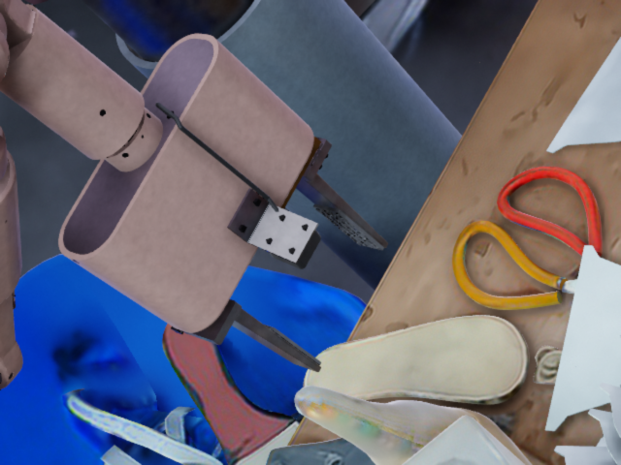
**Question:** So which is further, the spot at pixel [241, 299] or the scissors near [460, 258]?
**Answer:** The spot at pixel [241, 299].

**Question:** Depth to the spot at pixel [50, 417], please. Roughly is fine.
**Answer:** Approx. 1.6 m.

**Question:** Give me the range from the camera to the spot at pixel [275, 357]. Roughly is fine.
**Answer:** Approx. 1.5 m.

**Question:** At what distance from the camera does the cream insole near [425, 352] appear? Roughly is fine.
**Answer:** Approx. 1.2 m.

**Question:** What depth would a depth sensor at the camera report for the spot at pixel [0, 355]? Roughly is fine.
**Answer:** Approx. 1.0 m.

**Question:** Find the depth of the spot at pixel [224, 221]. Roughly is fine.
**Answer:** Approx. 0.9 m.

